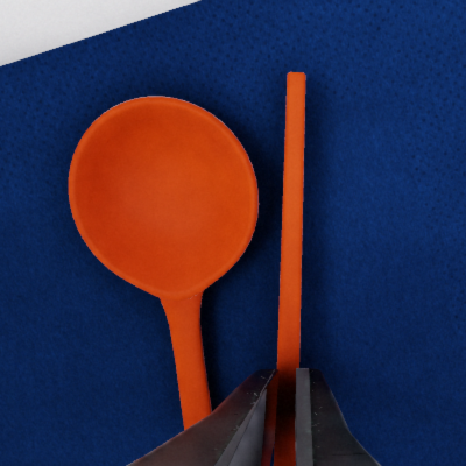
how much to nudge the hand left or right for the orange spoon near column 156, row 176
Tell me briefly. 0.032 metres to the left.
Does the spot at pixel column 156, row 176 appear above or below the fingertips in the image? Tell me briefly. The spot at pixel column 156, row 176 appears above the fingertips in the image.
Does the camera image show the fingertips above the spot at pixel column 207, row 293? No.
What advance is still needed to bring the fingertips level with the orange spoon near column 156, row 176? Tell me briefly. Something like 0.029 metres.
